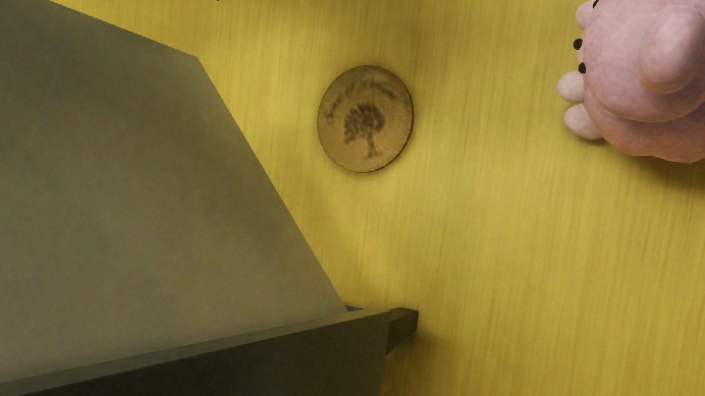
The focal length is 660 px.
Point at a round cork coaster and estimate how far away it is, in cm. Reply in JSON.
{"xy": [367, 127], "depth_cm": 63.1}
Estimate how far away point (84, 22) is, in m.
0.436
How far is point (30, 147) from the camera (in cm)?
32.8
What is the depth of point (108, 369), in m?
0.265
